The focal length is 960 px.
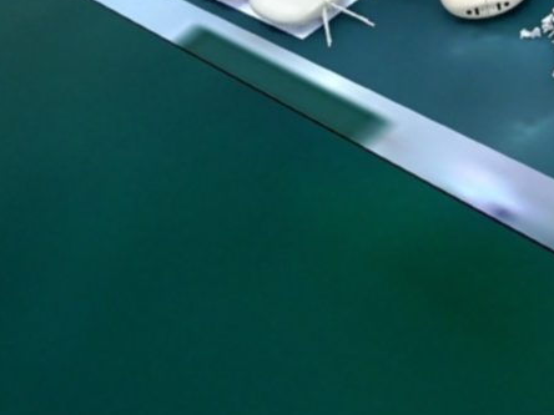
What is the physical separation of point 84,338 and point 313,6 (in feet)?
1.315

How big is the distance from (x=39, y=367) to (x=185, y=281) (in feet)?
0.439

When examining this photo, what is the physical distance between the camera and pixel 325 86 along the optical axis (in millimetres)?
889

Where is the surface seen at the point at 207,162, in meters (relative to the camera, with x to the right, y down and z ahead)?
(-0.063, -0.041, 0.873)

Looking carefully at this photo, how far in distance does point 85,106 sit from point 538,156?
0.484 meters

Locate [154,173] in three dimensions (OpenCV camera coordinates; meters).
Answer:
(-0.113, -0.031, 0.888)

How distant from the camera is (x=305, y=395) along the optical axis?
0.664 meters

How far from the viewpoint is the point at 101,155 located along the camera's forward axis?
93.6cm

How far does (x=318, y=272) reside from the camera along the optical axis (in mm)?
737

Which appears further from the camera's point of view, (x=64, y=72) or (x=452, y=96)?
(x=64, y=72)

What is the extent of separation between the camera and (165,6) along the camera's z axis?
108.4 cm

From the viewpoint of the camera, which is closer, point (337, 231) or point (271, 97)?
point (337, 231)

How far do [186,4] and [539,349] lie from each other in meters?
0.615

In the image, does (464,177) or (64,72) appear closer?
(464,177)

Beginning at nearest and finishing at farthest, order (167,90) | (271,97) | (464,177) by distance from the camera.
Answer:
(464,177), (271,97), (167,90)

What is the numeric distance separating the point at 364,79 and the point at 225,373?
0.324 m

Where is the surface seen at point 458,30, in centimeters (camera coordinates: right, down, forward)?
(16.9, -16.5, 88.4)

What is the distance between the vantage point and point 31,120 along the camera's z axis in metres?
1.019

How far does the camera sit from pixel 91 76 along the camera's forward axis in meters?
1.038

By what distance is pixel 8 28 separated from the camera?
3.861 ft

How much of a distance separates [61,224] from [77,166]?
0.253 ft

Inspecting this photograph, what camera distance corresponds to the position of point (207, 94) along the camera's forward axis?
3.100 feet

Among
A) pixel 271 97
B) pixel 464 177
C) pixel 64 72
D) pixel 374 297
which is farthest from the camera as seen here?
pixel 64 72
